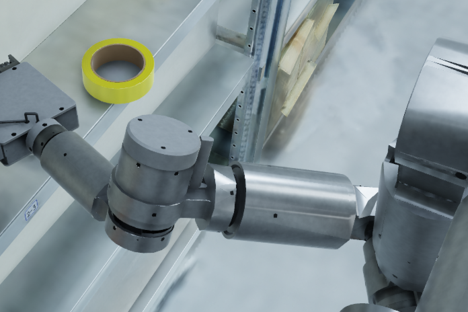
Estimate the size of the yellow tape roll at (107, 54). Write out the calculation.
Real size ≈ 10.3 cm
Opposite edges: (82, 73), (153, 68)
Apparent size = √((153 - 82)² + (73 - 68)²) = 71 px
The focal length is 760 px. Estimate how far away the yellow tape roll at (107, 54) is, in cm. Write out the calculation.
Distance from the camera = focal length · real size / apparent size = 760 · 10.3 / 71 = 110.3 cm
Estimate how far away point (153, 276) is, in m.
1.804
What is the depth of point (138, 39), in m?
1.179
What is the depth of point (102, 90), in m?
1.073
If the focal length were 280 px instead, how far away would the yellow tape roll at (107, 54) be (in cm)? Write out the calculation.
Distance from the camera = focal length · real size / apparent size = 280 · 10.3 / 71 = 40.6 cm
